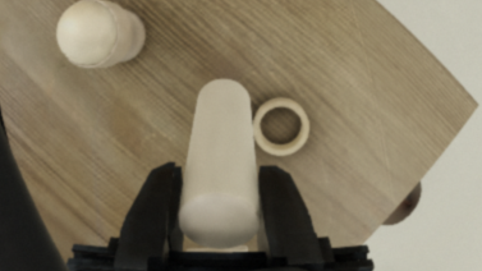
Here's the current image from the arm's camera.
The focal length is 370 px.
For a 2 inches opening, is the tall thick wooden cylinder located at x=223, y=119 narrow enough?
yes
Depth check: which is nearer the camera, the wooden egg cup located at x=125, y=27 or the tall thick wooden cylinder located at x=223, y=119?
the tall thick wooden cylinder
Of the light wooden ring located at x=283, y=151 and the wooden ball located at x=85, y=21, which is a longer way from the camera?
Probably the light wooden ring.
